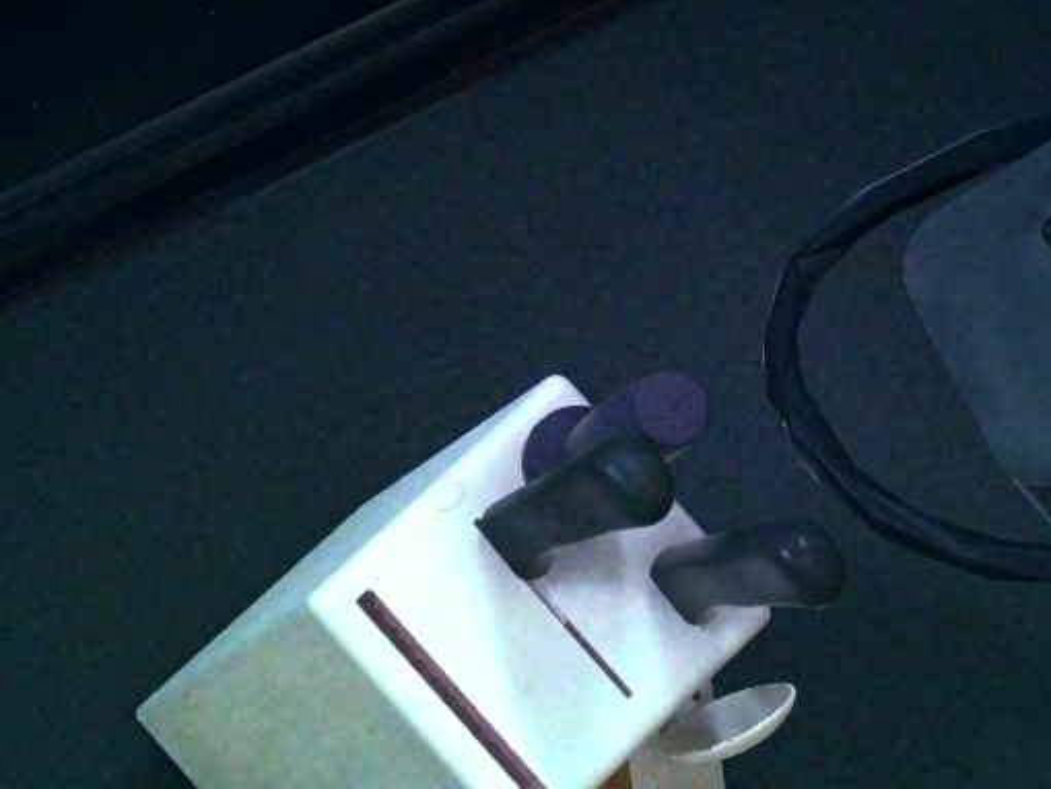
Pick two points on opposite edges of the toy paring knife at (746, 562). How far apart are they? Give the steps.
Actual size ≈ 1.5 cm
Endpoints: (741, 528), (753, 607)
Apparent size = sqrt((753 - 741)^2 + (607 - 528)^2) = 80 px
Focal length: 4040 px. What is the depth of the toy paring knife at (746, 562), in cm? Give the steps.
Depth = focal length * actual size / apparent size = 4040 * 1.5 / 80 = 75.8 cm
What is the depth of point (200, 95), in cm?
101.0
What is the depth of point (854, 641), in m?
0.911
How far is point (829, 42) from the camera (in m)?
1.021
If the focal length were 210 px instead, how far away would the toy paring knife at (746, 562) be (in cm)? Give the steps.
Depth = focal length * actual size / apparent size = 210 * 1.5 / 80 = 3.9 cm
